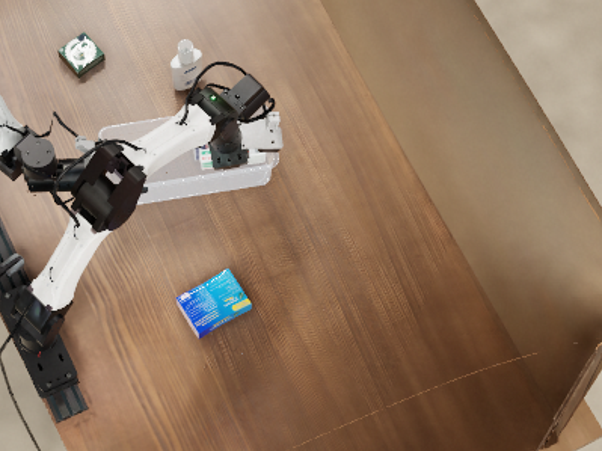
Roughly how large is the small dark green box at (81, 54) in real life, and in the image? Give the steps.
Actual size ≈ 7.0 cm
Endpoints: (66, 65), (96, 44)
Size in pixels = √((96 - 66)² + (65 - 44)²) = 37 px
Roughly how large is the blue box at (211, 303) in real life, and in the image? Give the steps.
Actual size ≈ 11.6 cm
Endpoints: (185, 319), (241, 287)
Size in pixels = √((241 - 185)² + (319 - 287)²) = 64 px
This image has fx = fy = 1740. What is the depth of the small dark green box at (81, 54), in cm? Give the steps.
Depth = focal length × actual size / size in pixels = 1740 × 7.0 / 37 = 329.2 cm
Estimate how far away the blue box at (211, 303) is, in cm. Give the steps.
Depth = focal length × actual size / size in pixels = 1740 × 11.6 / 64 = 315.4 cm
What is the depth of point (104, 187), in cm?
281.8
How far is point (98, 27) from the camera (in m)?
3.354
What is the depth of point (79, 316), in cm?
314.1
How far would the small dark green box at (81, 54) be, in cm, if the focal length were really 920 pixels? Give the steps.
Depth = focal length × actual size / size in pixels = 920 × 7.0 / 37 = 174.1 cm
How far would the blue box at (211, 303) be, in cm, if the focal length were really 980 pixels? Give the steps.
Depth = focal length × actual size / size in pixels = 980 × 11.6 / 64 = 177.6 cm
